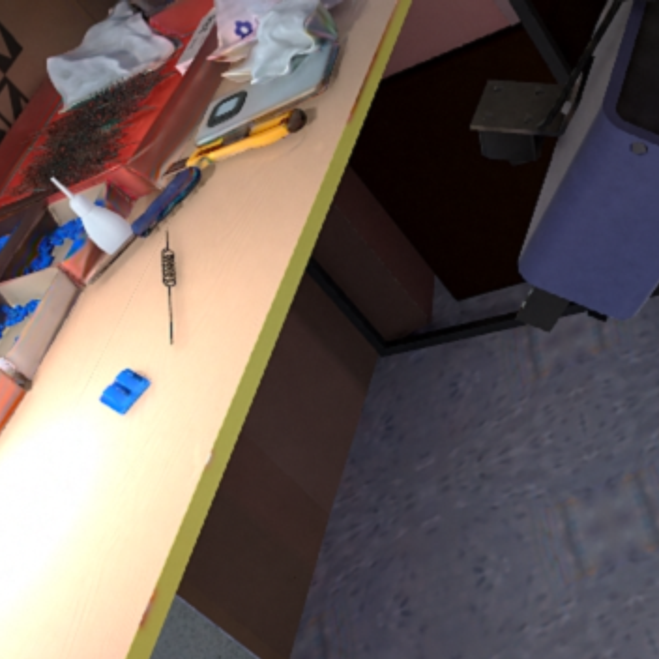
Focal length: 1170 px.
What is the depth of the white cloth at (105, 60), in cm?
147.0
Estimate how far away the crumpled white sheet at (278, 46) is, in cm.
119.1
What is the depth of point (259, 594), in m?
1.676
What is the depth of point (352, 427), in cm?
196.0
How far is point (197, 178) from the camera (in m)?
1.123
